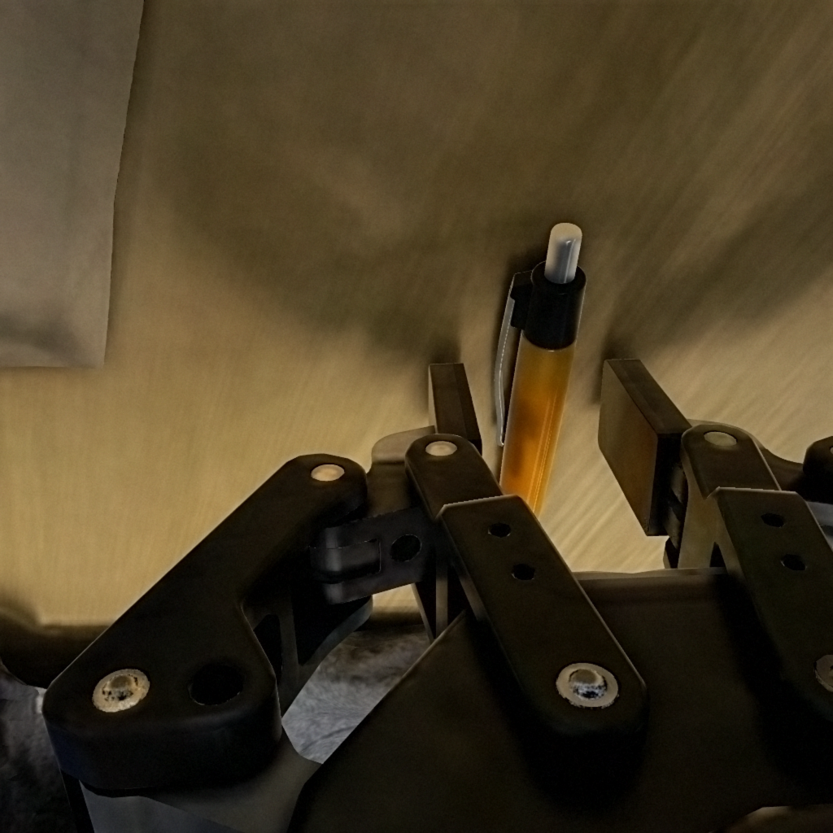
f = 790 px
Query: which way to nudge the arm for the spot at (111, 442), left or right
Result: left
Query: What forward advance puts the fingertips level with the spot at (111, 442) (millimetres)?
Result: 11 mm
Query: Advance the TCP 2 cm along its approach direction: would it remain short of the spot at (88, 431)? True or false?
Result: false
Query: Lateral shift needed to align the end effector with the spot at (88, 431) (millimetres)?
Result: 102 mm left
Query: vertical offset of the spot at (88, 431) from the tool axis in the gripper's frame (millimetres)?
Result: 10 mm down
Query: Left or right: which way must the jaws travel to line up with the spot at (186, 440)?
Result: left
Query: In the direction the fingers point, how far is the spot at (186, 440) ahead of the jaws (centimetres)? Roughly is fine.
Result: 1 cm
